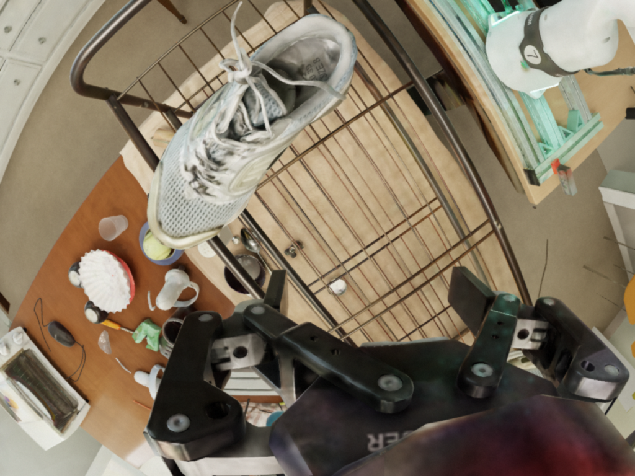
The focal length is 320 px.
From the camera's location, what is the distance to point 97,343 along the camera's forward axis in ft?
2.39

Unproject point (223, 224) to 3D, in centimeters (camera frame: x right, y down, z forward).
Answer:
(-9.2, -1.3, 30.2)

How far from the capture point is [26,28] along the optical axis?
2.566 ft

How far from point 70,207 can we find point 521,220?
2.47 meters

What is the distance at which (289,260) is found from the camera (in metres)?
0.68

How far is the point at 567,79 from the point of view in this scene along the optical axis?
1.570ft

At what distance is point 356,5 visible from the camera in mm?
274

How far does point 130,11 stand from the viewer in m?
0.18

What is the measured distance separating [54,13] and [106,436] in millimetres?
1886

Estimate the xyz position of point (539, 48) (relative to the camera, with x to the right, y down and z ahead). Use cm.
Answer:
(33.8, -28.8, 33.8)

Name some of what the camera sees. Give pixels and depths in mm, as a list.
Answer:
- white paper filters [101, 283]: 652 mm
- shoe rack [383, 105]: 465 mm
- white toaster oven [38, 372]: 656 mm

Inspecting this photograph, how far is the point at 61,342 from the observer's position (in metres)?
0.69

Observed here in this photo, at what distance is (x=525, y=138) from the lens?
0.51m

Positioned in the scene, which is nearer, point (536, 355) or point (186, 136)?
point (536, 355)

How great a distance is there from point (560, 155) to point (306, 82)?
634 millimetres

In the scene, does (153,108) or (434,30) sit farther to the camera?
(434,30)

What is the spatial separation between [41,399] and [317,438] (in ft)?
3.46

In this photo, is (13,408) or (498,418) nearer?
(498,418)
